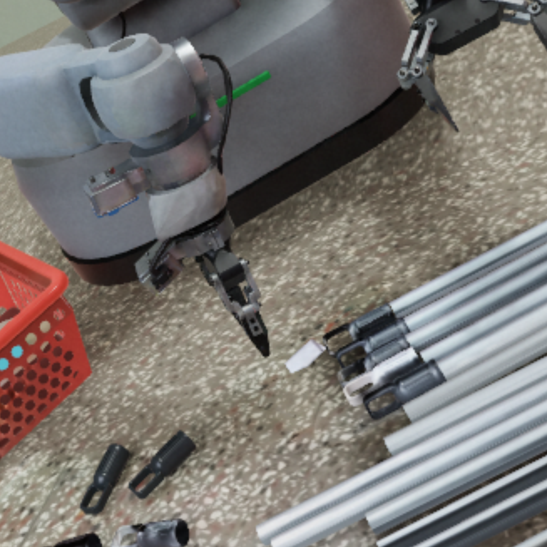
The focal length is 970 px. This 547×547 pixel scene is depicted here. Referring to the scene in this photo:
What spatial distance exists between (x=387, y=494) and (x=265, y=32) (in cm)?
59.0

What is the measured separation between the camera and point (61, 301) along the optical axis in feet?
3.965

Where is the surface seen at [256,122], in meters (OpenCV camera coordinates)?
(-0.021, -0.189, 1.211)

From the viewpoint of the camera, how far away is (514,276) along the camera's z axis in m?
1.020

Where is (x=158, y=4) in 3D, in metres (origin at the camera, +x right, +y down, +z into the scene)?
(-0.149, -0.349, 1.238)

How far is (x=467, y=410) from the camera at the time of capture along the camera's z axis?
2.992ft

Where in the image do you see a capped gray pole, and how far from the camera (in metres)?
(439, 308), 1.026 metres

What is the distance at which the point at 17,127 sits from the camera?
962 mm

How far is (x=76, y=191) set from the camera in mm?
1215

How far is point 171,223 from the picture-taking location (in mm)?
920

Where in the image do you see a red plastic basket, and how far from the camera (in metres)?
(10, 260), 1.309 metres

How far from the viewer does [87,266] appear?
130.7cm

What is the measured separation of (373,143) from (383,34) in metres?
0.138

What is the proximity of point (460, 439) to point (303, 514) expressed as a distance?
158 mm

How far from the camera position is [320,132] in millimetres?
1238
